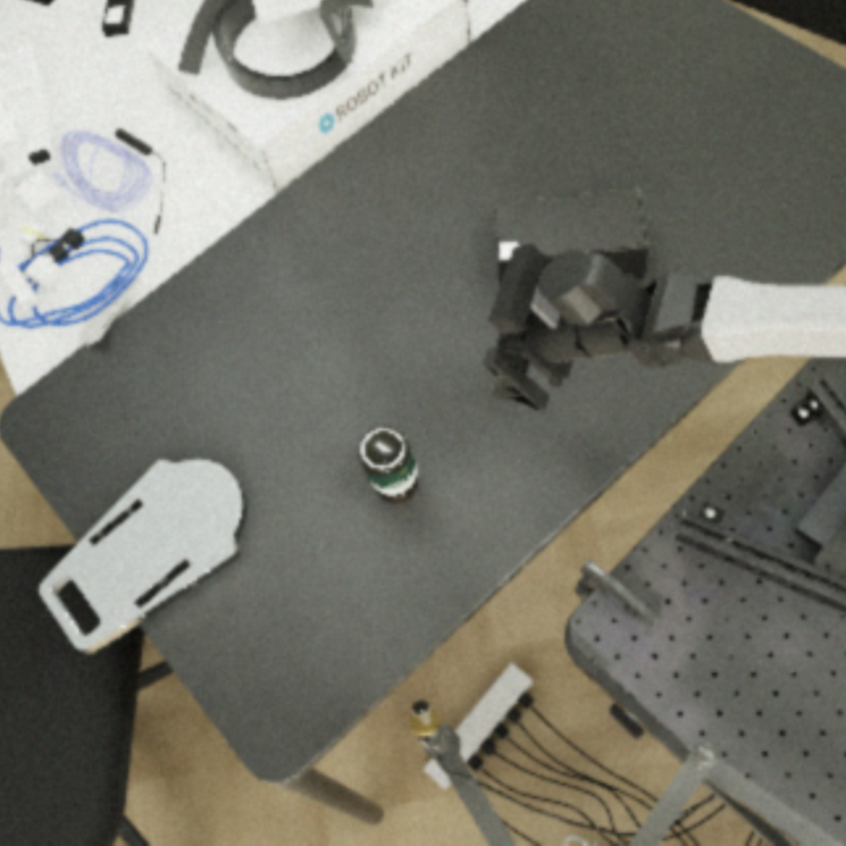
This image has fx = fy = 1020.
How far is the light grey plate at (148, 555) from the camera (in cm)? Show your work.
Real size ~ 28.5 cm
Edges: (50, 607), (238, 483)
Apparent size = sqrt((238 - 50)**2 + (607 - 483)**2) = 225 px
Depth = focal length * real size / apparent size = 1020 * 28.5 / 225 = 129.2 cm
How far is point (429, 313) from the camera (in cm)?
144.9
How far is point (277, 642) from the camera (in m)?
1.26
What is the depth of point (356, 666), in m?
1.23
